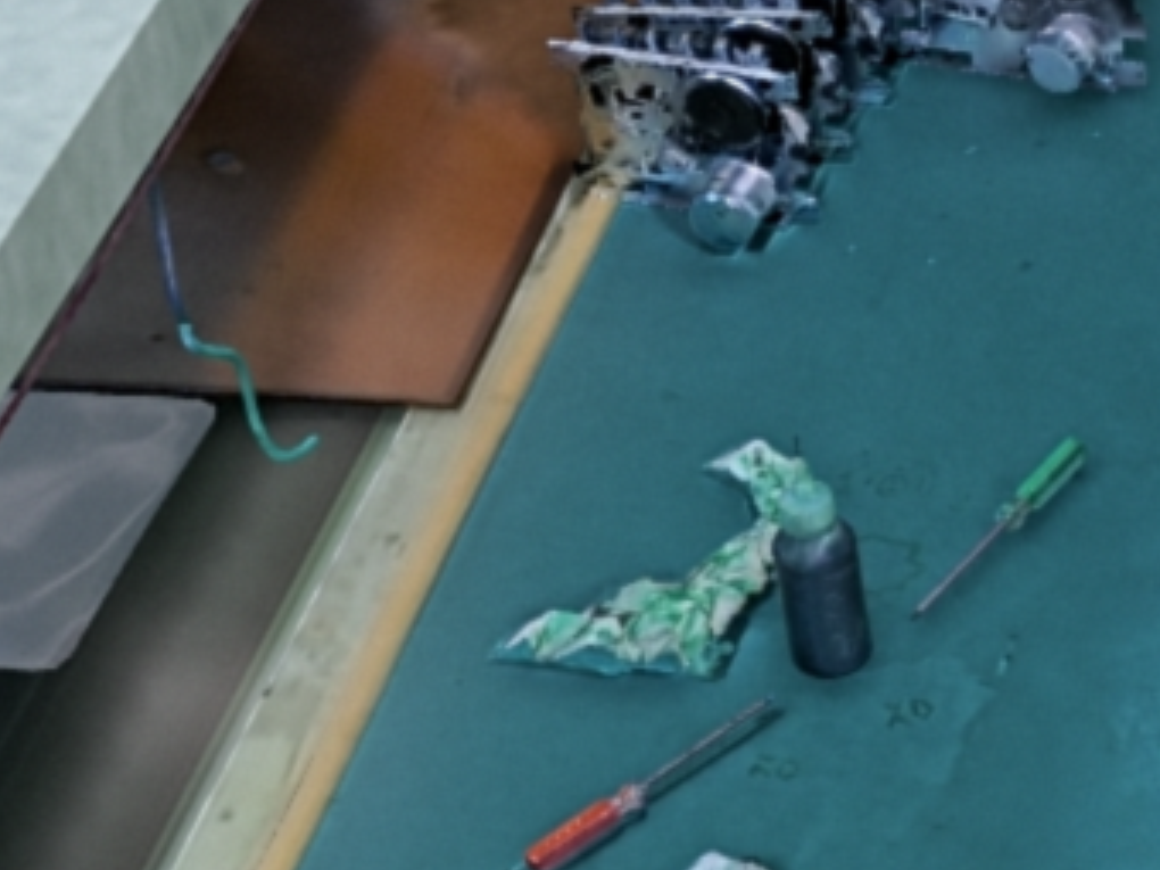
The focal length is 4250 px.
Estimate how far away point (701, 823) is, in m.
1.68
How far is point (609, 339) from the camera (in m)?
1.92
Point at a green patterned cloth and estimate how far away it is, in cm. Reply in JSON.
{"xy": [619, 639], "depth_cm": 174.8}
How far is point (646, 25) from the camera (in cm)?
197.5
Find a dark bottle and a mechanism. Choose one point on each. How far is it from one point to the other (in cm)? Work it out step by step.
Dark bottle: pixel (820, 653), depth ≈ 172.6 cm
Mechanism: pixel (704, 141), depth ≈ 194.8 cm
Gap in the image plane ≈ 24.0 cm
Depth gap = 194.8 - 172.6 = 22.2 cm
Straight-line distance = √(gap in the image plane² + depth gap²) = √(24.0² + 22.2²) = 32.7 cm
